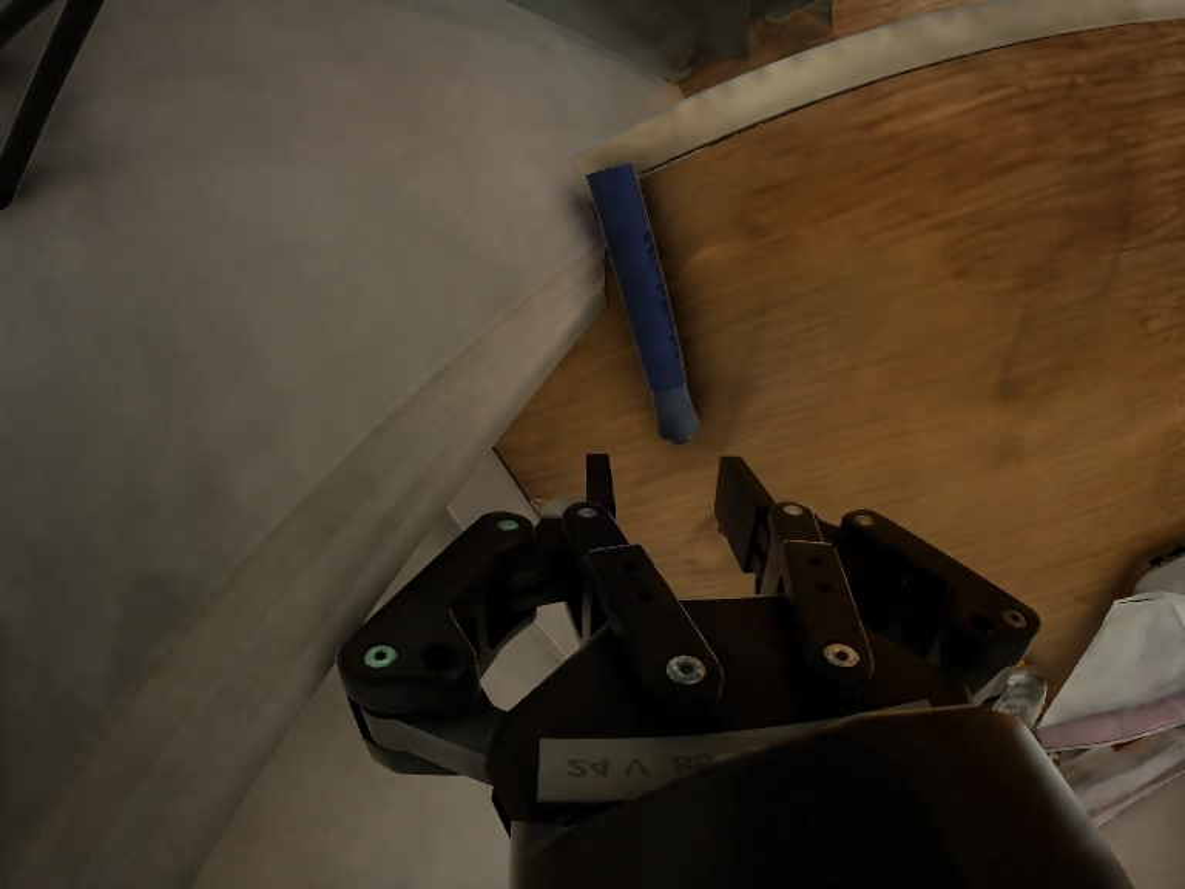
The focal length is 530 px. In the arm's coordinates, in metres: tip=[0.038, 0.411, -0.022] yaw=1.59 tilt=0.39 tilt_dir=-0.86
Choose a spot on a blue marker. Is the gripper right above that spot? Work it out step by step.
Blue marker: at (613, 207)
Spot straight below the gripper: (684, 397)
Error right in the image ≈ -0.033 m
Error up in the image ≈ 0.076 m
Image right, in the arm's axes = (cos(yaw), sin(yaw)) = (cos(1.59), sin(1.59)) = (-0.019, 1.000)
Image up, in the arm's axes = (-sin(yaw), cos(yaw)) = (-1.000, -0.019)
Move = error right * image right + error up * image up = -0.033 * (-0.019, 1.000) + 0.076 * (-1.000, -0.019) = (-0.075, -0.034) m
New position = tip + move = (0.038, 0.411) + (-0.075, -0.034) = (-0.037, 0.377) m
Length of the move = sqrt((-0.075)^2 + (-0.034)^2) = 0.082 m
Lined up (within 0.02 m)? 0.082 >= 0.02, so no
